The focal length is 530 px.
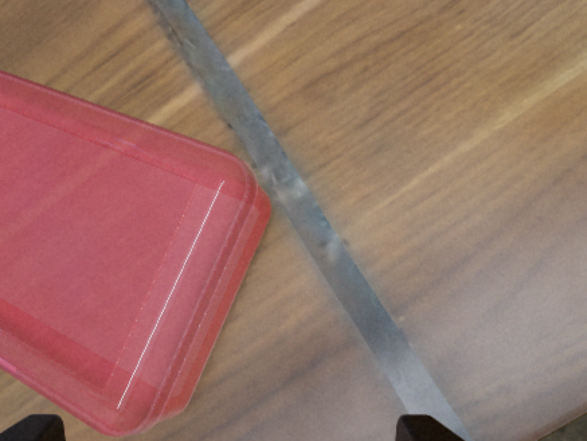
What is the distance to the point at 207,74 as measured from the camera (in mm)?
278

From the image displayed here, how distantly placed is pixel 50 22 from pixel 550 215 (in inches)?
11.58

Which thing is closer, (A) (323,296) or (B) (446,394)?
(B) (446,394)

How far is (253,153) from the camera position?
26.1 cm

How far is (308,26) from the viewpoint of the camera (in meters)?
0.27

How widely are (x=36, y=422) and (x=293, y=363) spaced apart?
0.18 meters

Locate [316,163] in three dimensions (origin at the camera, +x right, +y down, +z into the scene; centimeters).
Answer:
(1.0, -2.7, 25.2)

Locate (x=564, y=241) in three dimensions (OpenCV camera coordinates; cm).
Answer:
(10.8, 0.9, 21.9)

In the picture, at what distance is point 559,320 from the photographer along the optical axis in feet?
0.70

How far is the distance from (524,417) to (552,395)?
13 mm

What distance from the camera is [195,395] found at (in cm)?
24.1

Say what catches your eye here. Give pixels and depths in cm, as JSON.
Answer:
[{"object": "translucent pink container", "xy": [47, 226], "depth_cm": 21.4}]

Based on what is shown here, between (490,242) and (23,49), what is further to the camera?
(23,49)

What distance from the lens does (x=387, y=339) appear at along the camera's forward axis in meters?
0.23

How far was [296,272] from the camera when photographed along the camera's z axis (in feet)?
0.80

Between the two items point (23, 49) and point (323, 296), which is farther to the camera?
point (23, 49)

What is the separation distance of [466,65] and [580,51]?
0.04 metres

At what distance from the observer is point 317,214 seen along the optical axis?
0.808 ft
